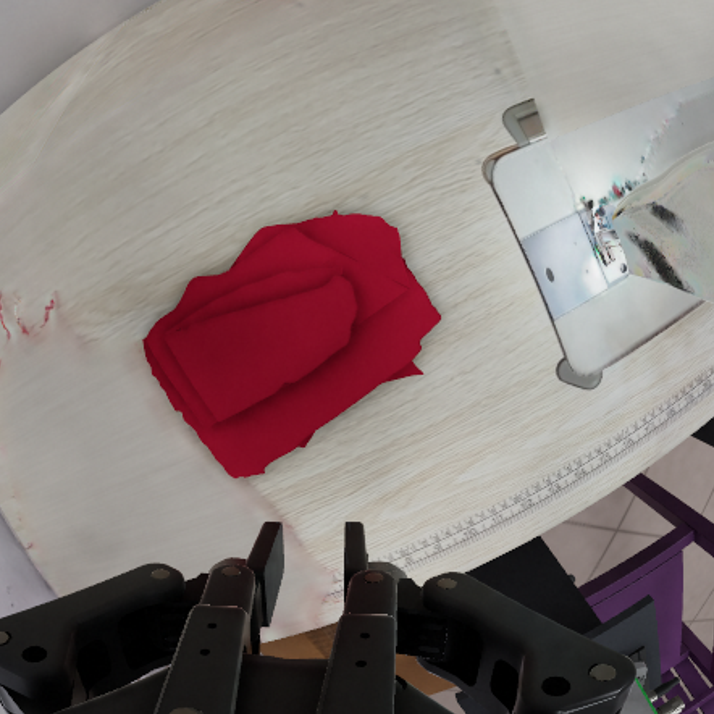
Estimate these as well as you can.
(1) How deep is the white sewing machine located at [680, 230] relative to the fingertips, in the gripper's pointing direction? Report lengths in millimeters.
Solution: 24mm
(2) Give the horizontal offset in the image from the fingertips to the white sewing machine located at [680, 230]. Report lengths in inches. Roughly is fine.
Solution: 7in to the right
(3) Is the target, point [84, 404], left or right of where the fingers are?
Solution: left
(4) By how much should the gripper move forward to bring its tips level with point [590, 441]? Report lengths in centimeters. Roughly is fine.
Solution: 17cm
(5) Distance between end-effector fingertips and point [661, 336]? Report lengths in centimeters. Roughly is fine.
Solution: 32cm
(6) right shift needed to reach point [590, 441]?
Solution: yes
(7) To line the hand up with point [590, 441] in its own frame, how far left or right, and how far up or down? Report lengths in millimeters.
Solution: 208mm to the right; 11mm down
